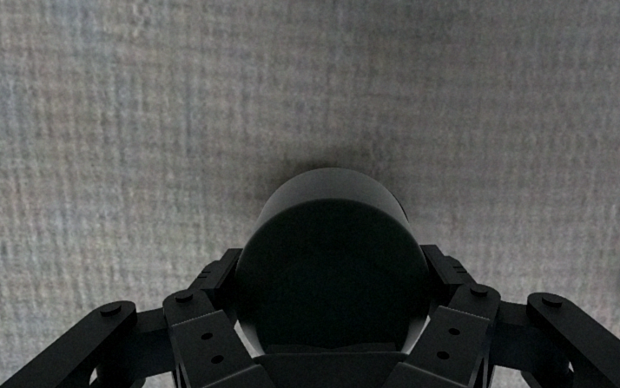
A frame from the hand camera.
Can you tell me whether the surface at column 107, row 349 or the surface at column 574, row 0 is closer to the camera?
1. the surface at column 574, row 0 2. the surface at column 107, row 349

2

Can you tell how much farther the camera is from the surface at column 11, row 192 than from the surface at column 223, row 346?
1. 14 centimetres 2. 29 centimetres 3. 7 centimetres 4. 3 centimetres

1

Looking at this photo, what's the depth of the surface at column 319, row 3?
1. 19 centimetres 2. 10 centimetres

1

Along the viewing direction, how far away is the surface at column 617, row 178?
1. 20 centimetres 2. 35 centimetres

1

